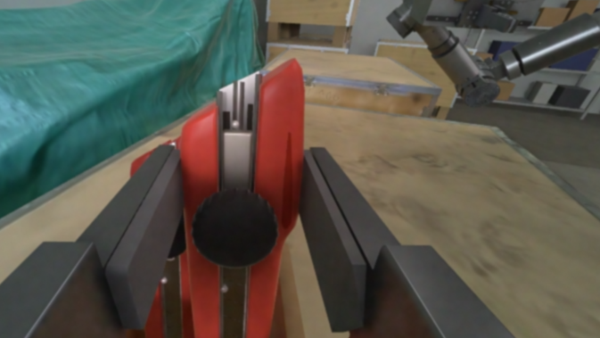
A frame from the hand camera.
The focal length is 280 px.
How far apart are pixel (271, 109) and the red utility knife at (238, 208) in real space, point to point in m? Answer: Roughly 0.02 m
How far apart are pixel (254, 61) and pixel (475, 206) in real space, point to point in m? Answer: Roughly 1.08 m
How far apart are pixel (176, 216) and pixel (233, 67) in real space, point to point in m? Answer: Roughly 1.04 m
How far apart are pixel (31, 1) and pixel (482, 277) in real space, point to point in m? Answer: Roughly 1.15 m
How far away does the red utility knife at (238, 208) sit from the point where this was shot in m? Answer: Roughly 0.06 m
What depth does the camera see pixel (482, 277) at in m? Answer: Roughly 0.28 m
